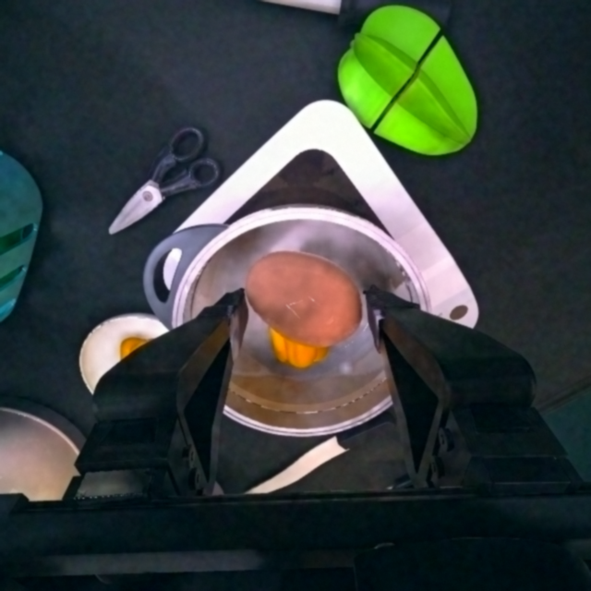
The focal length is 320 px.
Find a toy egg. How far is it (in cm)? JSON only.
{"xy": [289, 295], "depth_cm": 13.0}
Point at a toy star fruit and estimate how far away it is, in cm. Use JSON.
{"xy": [387, 66], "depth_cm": 14.9}
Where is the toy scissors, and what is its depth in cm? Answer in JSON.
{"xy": [186, 180], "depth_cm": 20.0}
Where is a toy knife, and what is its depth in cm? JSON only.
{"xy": [336, 442], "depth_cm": 28.3}
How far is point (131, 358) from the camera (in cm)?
8.8
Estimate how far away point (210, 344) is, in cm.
10.4
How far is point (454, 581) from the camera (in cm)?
4.3
